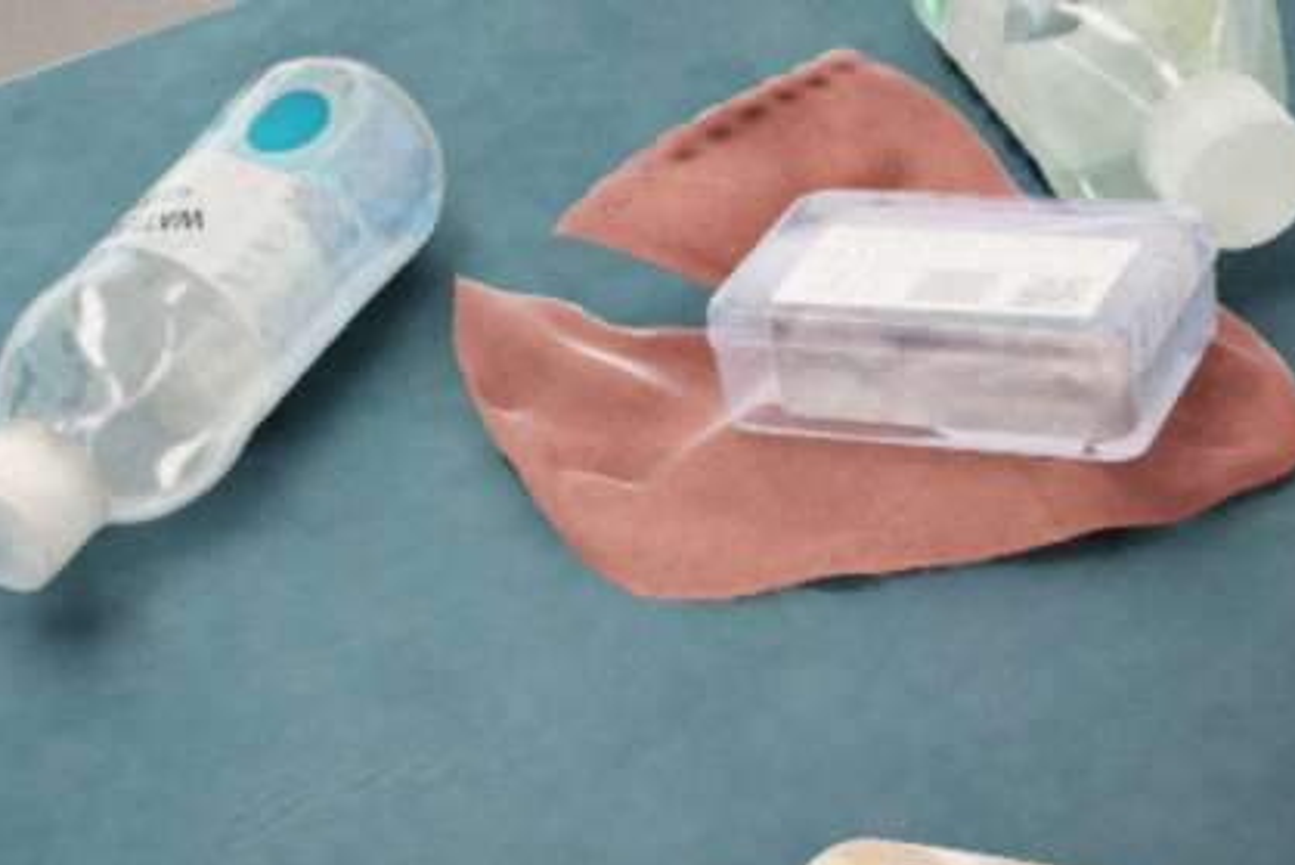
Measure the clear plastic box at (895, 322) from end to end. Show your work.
Physical size ≈ 10.1 cm
Opposite edges: (706, 315), (1213, 334)
Size in the image = √((1213 - 706)² + (334 - 315)²) = 507 px
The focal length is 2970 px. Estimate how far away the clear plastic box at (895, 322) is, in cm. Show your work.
Depth = focal length · physical size / size in the image = 2970 · 10.1 / 507 = 59.2 cm
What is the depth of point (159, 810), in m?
0.59
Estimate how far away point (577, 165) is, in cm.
73.8
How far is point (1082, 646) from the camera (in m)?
0.56
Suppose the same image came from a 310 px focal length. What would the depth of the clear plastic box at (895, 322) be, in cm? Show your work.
Depth = focal length · physical size / size in the image = 310 · 10.1 / 507 = 6.2 cm
